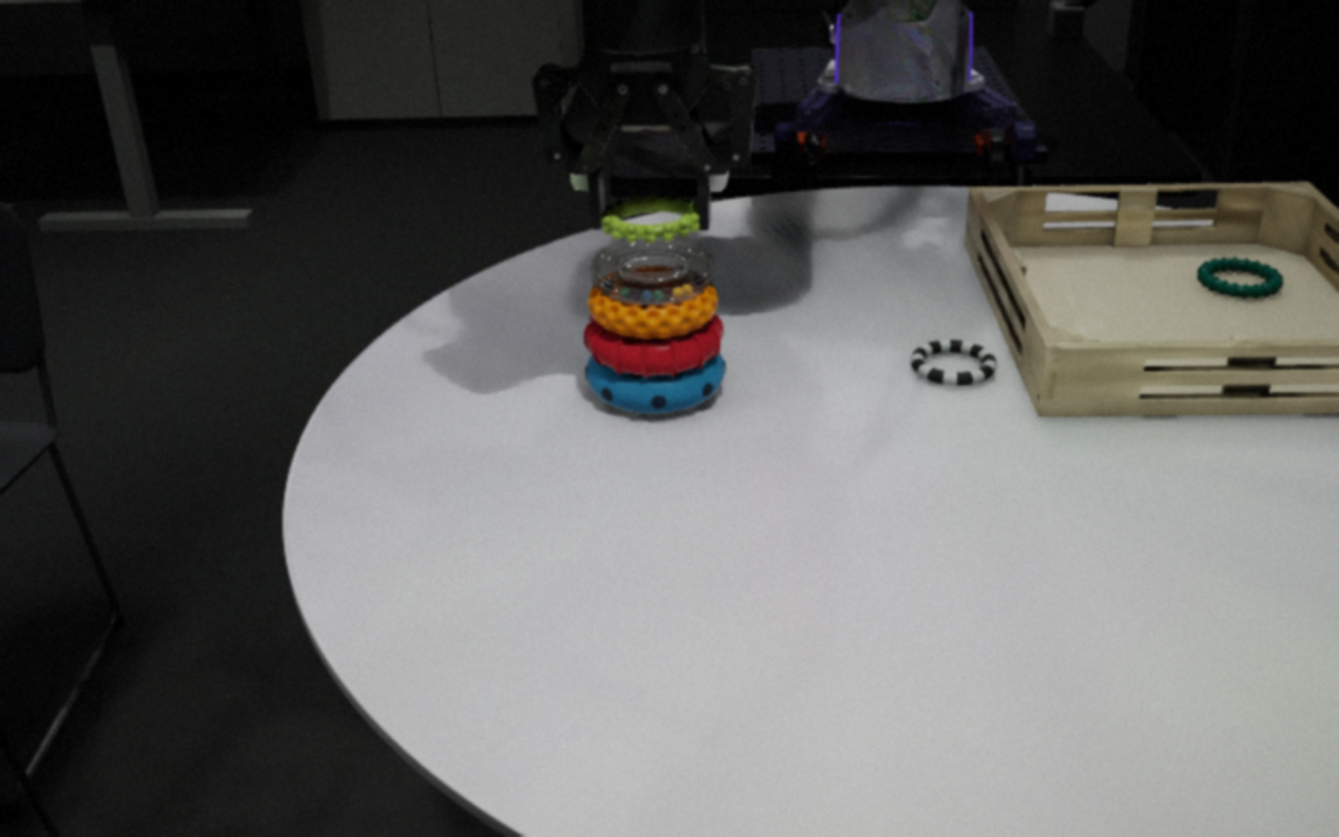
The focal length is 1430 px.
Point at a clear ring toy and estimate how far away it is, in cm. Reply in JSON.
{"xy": [700, 267], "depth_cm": 94.7}
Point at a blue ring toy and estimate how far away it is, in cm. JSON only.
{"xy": [679, 386], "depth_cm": 96.0}
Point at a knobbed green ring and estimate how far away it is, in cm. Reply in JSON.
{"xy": [633, 204], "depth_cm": 96.0}
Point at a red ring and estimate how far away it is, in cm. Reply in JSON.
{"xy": [605, 344], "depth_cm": 96.0}
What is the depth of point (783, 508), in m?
0.87
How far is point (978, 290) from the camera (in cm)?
114.2
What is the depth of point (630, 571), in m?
0.82
